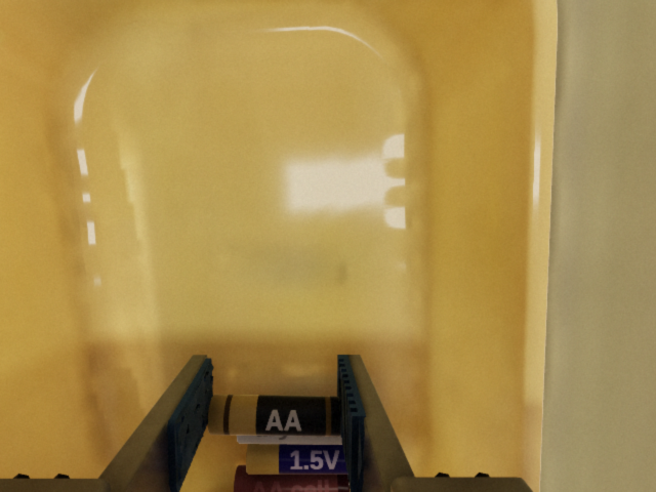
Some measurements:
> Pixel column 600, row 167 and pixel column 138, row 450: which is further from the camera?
Pixel column 600, row 167
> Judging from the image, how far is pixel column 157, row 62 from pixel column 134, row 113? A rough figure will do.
Approximately 2cm
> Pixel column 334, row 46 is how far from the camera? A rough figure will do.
Approximately 14cm
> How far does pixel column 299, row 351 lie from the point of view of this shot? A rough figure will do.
Approximately 16cm
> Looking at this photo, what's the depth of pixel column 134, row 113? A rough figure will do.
Approximately 14cm
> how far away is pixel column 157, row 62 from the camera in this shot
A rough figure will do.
Approximately 14cm
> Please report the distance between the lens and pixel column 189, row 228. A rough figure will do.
Approximately 15cm
